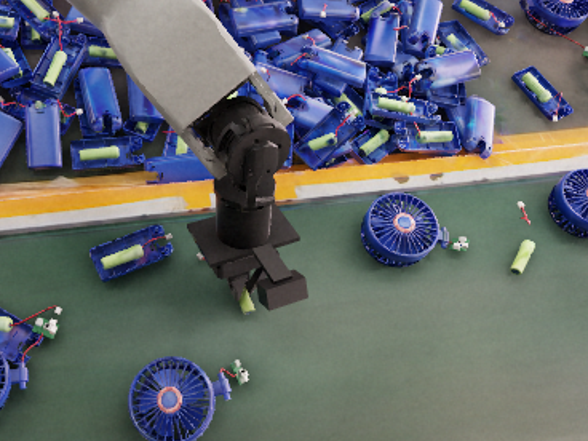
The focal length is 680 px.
### Say which is nearer to the lens: the blue casing at [32, 2] or the spot at pixel [104, 315]. Reply in plain English.
Should be the spot at pixel [104, 315].

### distance camera the spot at pixel [189, 312]
Use inches. No need to be exact. Reply in plain English.
30 inches or so.

### Estimate how far from the lens the spot at pixel [385, 26] is. Use inches. No need to be exact. Reply in plain English.
Close to 39 inches.

